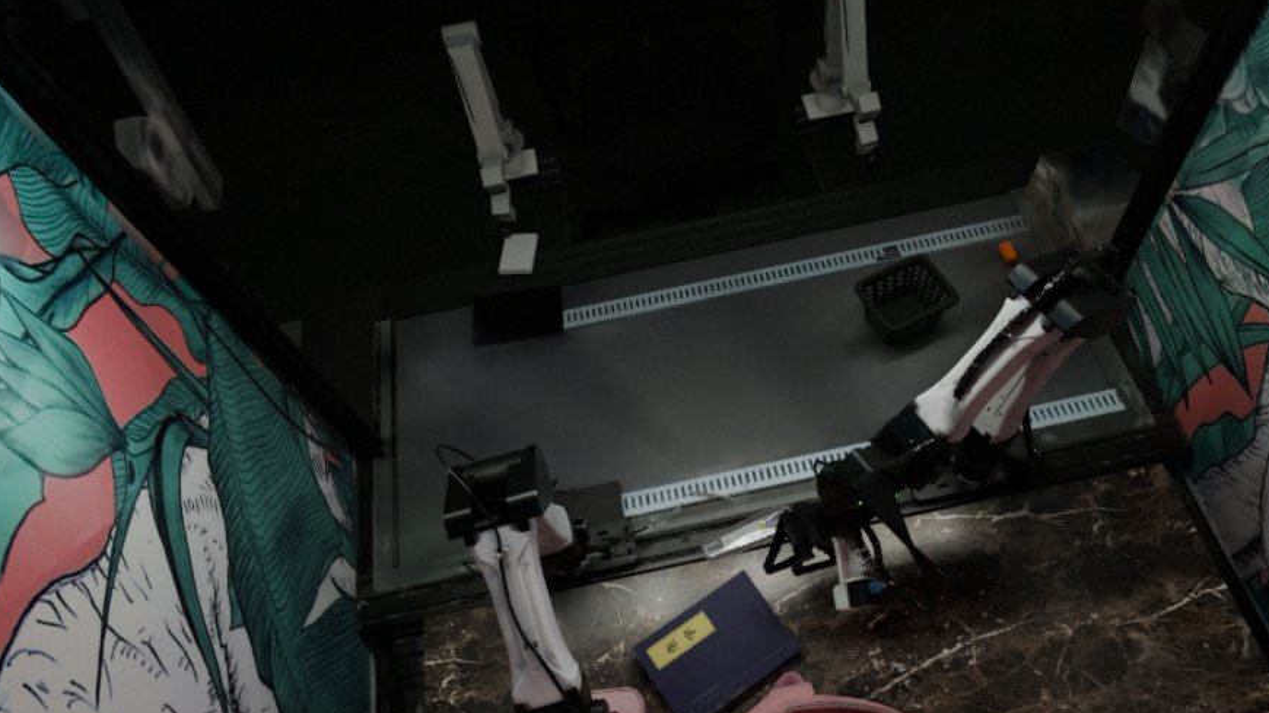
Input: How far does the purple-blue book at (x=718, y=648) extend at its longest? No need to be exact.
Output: 19 centimetres
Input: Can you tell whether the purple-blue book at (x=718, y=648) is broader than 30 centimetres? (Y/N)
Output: N
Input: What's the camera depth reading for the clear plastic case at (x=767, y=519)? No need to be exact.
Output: 124 centimetres
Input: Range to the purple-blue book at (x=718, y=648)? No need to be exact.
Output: 114 centimetres
